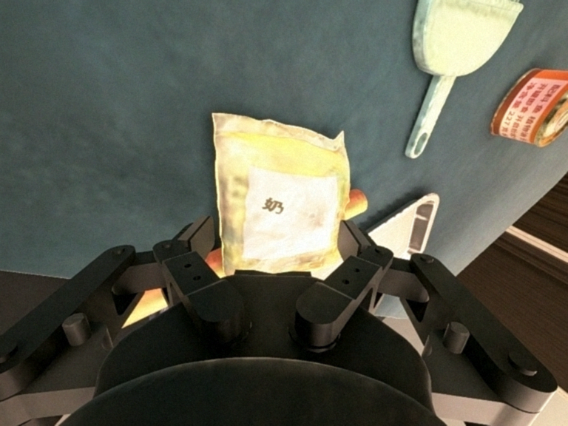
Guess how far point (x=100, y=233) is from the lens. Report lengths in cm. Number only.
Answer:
14.4
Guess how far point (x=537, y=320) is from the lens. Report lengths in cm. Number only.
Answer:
101.1
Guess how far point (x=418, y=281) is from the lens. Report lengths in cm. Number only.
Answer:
9.7
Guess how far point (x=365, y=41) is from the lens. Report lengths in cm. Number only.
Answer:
15.6
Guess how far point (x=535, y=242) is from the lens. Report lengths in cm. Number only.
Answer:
113.8
